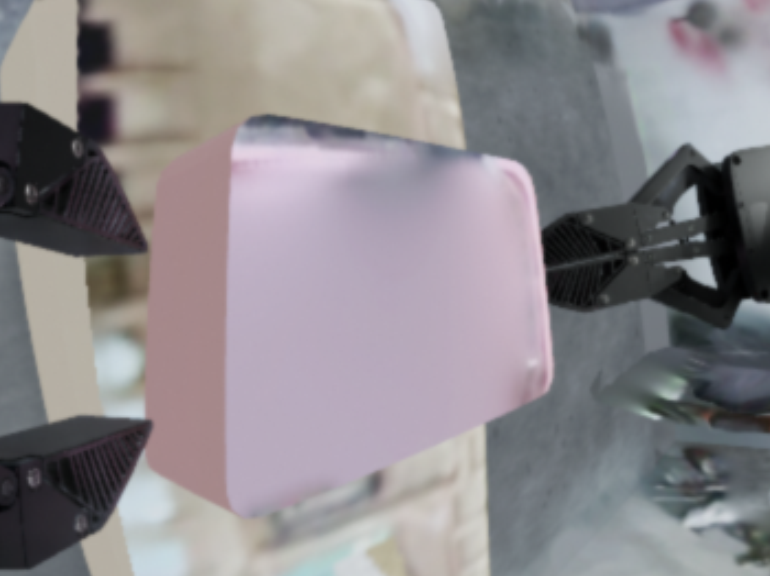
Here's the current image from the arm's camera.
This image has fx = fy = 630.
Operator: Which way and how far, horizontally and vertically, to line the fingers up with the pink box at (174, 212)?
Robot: right: 1.4 cm, up: 4.2 cm
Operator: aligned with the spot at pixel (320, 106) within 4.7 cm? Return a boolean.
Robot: false
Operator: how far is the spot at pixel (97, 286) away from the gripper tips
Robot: 3.4 cm
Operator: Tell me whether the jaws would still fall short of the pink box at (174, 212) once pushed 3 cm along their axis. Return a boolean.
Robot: false
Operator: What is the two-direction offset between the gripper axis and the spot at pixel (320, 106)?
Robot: right: 5.6 cm, up: 10.0 cm
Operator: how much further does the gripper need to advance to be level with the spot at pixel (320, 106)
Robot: 7.4 cm
